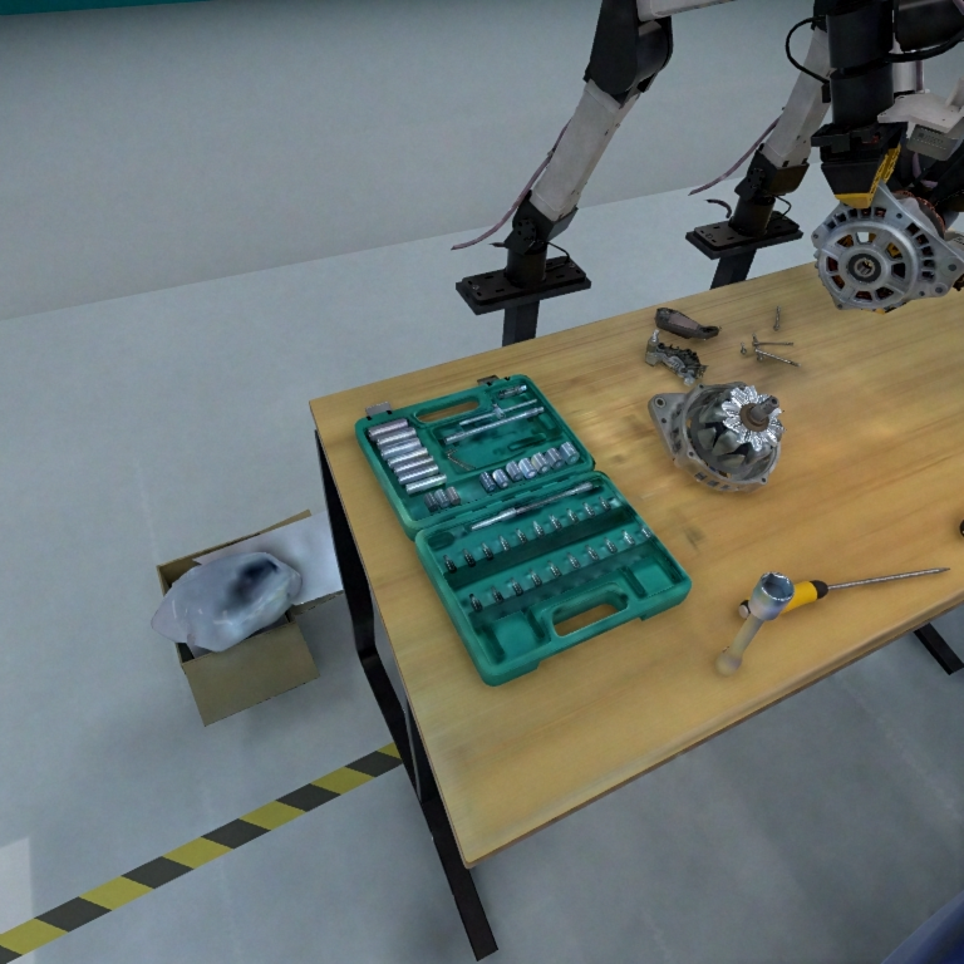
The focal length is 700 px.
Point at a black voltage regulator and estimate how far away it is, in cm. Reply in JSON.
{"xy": [683, 324], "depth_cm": 108.3}
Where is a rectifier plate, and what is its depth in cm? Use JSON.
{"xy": [685, 369], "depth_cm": 101.9}
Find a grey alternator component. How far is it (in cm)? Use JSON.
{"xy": [727, 456], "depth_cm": 84.6}
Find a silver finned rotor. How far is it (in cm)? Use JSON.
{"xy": [733, 421], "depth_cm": 82.2}
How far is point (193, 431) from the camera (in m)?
1.947
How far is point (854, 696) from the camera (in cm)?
151.0
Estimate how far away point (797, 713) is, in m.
1.477
